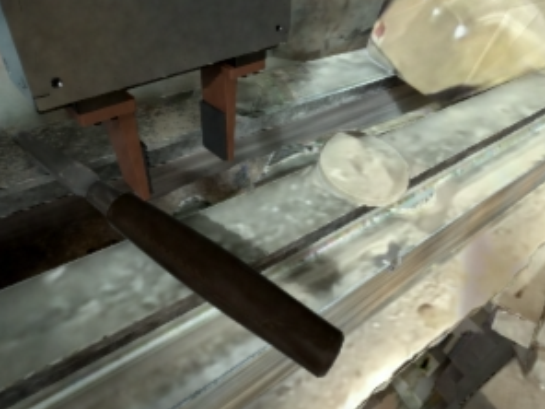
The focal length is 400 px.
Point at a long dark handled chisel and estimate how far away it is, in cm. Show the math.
Location: (146, 220)
Endpoints: (155, 263), (184, 223)
Size in the image = √((184 - 155)² + (263 - 223)²) = 49 px
True size ≈ 3.0 cm
Depth = focal length · true size / size in the image = 400 · 3.0 / 49 = 24.5 cm
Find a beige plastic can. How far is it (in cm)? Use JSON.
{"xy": [435, 2], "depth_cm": 43.5}
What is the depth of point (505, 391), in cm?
57.5
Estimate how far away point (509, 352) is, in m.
0.58
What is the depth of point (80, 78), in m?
0.17
